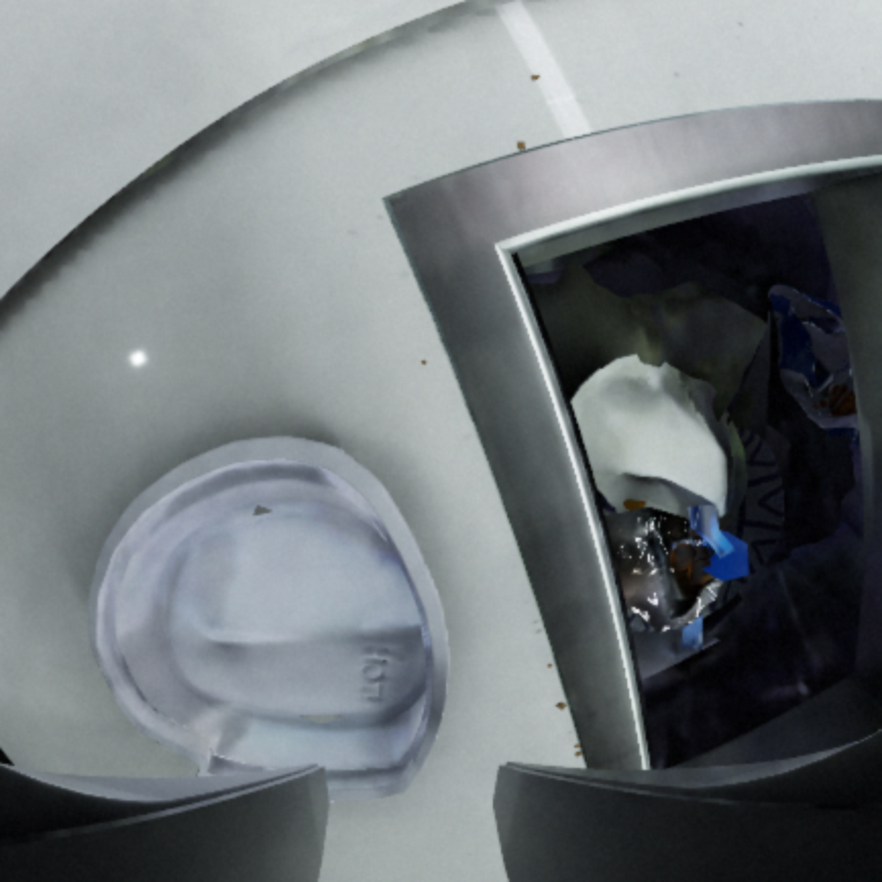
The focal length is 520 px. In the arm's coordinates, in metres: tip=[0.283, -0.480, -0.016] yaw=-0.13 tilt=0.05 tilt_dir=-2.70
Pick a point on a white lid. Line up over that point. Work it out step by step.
White lid: pixel (339, 591)
Going straight down, the gripper lands at: (414, 686)
Gap right in the image: about -0.016 m
Gap up in the image: about 0.026 m
Image right, in the arm's axes = (cos(yaw), sin(yaw)) = (cos(-0.13), sin(-0.13)) = (0.992, -0.130)
Image up, in the arm's axes = (-sin(yaw), cos(yaw)) = (0.130, 0.992)
Move = gap right * image right + gap up * image up = -0.016 * (0.992, -0.130) + 0.026 * (0.130, 0.992) = (-0.012, 0.028) m
Goal = tip + move = (0.283, -0.480) + (-0.012, 0.028) = (0.271, -0.452) m
Length of the move = sqrt((-0.012)^2 + 0.028^2) = 0.030 m
Lined up to begin with (within 0.02 m)? 0.030 >= 0.02, so no
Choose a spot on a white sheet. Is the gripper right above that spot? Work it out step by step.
White sheet: pixel (322, 25)
Going straight down, the gripper lands at: (414, 686)
Gap right in the image: about -0.018 m
Gap up in the image: about 0.140 m
Image right, in the arm's axes = (cos(yaw), sin(yaw)) = (cos(-0.13), sin(-0.13)) = (0.992, -0.130)
Image up, in the arm's axes = (-sin(yaw), cos(yaw)) = (0.130, 0.992)
Move = gap right * image right + gap up * image up = -0.018 * (0.992, -0.130) + 0.140 * (0.130, 0.992) = (0.000, 0.141) m
Goal = tip + move = (0.283, -0.480) + (0.000, 0.141) = (0.283, -0.339) m
Length of the move = sqrt(0.000^2 + 0.141^2) = 0.141 m
Lined up (within 0.02 m)? 0.141 >= 0.02, so no
